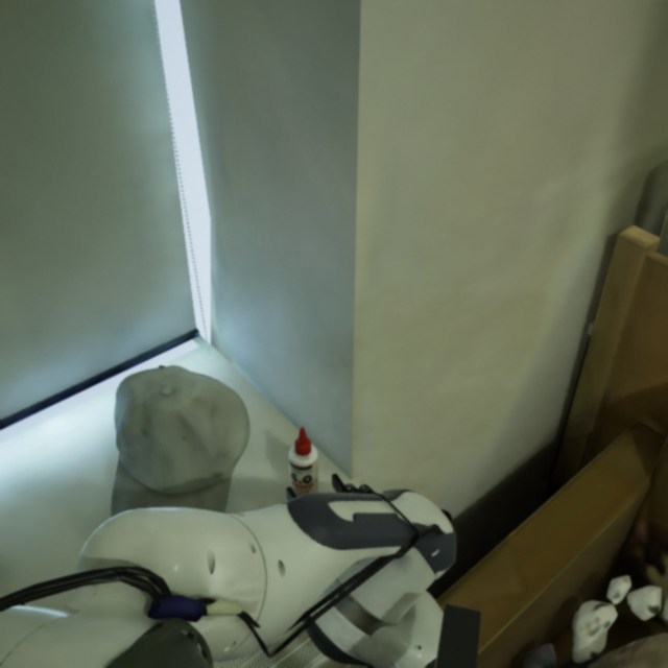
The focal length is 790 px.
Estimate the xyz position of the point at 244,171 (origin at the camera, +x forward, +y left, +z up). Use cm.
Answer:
(108.4, 12.3, 22.4)

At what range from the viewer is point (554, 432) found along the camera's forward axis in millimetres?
1671

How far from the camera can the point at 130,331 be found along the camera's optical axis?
132.8cm

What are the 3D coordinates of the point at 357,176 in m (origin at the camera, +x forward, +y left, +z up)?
(0.879, -0.026, 0.176)

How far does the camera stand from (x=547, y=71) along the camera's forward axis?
1009mm

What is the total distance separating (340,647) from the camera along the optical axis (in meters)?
0.775

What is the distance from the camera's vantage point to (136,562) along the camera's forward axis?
50.5cm

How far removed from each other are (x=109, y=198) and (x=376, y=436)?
1.762 ft

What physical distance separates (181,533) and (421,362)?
692mm

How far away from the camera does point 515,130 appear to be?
3.376 feet

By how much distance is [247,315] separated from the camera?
1.275m

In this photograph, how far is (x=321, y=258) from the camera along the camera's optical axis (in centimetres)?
101.3

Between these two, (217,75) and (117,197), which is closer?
(217,75)

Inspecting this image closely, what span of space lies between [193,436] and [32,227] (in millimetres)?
380

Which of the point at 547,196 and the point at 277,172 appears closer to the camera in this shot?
the point at 277,172

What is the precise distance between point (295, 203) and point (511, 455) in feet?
2.672

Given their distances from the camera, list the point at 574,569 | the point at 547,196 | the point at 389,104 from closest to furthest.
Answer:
the point at 389,104
the point at 547,196
the point at 574,569
